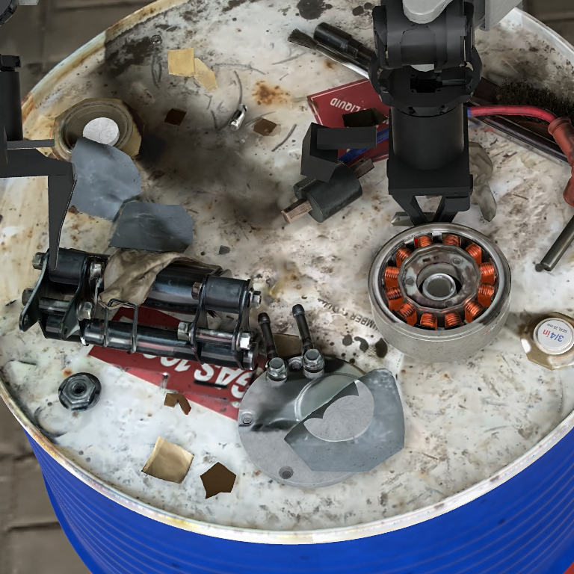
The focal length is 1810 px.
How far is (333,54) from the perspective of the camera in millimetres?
1655

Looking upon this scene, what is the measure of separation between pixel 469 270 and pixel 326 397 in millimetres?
157

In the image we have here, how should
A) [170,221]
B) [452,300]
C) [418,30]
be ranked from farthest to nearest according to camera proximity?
[170,221] → [452,300] → [418,30]

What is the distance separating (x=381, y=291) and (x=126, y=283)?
21.0cm

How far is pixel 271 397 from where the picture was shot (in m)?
1.464

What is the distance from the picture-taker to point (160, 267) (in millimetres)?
1504

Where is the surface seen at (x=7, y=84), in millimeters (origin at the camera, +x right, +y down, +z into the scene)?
(-215, -155, 1388)

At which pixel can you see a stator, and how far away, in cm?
[424, 289], 147.4 cm

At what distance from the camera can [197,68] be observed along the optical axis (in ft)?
5.481

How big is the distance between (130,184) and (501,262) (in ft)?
1.137

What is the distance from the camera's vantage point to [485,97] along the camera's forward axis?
160.5 centimetres

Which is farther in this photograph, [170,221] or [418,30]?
[170,221]

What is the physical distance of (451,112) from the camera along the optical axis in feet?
4.655

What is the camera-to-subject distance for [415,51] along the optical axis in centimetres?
137.0

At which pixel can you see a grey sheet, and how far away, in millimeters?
(383, 433), 1435 millimeters

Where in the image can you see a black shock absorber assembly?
(60, 320)

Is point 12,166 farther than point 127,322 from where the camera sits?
No

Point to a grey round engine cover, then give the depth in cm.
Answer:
[262,412], 145.8 cm

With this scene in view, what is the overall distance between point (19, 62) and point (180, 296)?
0.238 meters

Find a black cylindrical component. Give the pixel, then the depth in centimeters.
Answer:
(334,195), 154.2 centimeters

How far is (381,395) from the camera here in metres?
1.453

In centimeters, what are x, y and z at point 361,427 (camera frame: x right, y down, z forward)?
(5.9, 11.1, 143.9)
